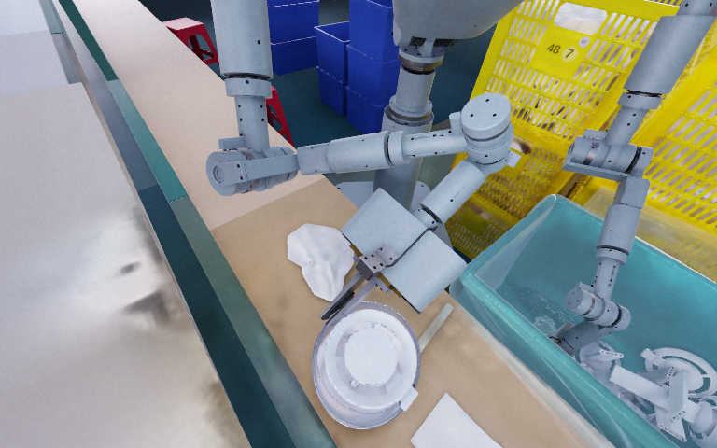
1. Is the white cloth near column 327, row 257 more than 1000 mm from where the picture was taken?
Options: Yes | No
No
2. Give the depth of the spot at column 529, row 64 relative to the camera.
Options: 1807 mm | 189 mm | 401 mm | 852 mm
852 mm
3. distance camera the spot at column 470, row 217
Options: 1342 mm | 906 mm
1342 mm
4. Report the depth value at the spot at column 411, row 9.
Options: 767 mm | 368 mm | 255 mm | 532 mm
532 mm
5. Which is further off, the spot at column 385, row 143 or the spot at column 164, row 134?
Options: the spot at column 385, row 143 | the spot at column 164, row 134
the spot at column 164, row 134
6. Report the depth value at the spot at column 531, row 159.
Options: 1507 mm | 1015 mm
1015 mm
